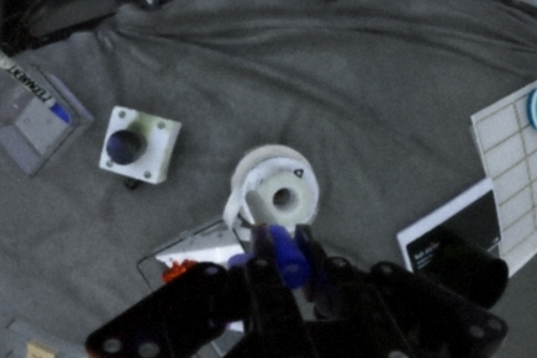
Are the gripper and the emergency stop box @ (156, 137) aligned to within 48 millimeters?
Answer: nope
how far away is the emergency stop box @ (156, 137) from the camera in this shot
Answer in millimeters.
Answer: approx. 363 millimeters
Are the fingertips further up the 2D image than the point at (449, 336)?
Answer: yep
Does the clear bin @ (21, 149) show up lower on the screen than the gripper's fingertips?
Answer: nope
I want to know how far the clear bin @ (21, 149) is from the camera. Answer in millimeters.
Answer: approx. 364 millimeters
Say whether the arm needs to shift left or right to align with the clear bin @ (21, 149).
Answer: left
